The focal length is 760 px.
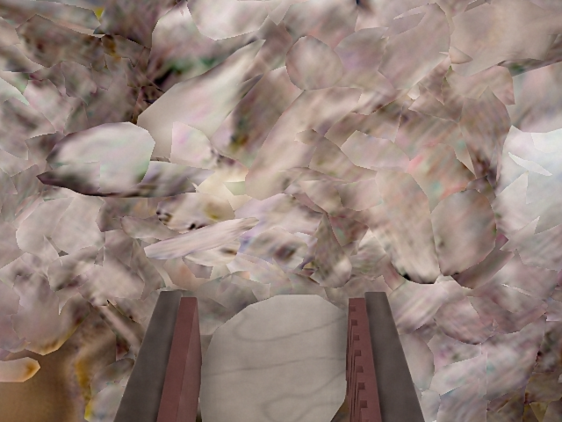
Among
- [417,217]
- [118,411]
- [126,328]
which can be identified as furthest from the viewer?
[126,328]

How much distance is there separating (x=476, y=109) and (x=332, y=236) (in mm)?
38

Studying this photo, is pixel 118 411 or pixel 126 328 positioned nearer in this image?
pixel 118 411

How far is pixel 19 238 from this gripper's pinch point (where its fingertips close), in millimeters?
58

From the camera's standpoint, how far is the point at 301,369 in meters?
0.151

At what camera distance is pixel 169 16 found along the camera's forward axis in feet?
0.458

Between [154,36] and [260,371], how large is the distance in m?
0.067

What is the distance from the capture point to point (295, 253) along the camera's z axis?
160mm

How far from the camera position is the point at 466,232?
0.142 m

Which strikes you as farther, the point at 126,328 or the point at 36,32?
the point at 126,328

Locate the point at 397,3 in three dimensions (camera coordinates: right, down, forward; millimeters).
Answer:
(21, -37, 138)

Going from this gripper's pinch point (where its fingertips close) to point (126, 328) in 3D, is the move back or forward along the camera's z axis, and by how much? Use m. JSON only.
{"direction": "forward", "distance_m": 0.020}

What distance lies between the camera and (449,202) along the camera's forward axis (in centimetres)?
14.2

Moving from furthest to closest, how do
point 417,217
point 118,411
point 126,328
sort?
point 126,328 → point 417,217 → point 118,411

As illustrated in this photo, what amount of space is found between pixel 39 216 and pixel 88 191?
0.134 ft

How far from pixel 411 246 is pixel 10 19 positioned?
85 mm

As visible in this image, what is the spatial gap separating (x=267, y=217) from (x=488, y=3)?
0.188 ft

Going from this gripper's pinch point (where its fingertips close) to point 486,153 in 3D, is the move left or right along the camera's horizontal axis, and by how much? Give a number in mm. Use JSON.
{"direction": "right", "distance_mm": 41}

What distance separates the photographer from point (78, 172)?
0.120 m

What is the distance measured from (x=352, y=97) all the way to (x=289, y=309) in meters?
0.044

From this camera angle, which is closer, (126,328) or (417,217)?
(417,217)

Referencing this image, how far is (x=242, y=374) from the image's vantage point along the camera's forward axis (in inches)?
5.94

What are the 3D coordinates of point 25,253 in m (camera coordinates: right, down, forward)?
(-0.057, 0.010, 0.170)

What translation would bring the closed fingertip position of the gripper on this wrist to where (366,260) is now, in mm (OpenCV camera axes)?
(20, -15, 10)

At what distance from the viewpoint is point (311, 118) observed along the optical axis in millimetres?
139

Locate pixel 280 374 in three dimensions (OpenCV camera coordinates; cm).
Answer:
(0.0, 3.2, 15.0)

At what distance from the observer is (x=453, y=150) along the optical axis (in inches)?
5.79
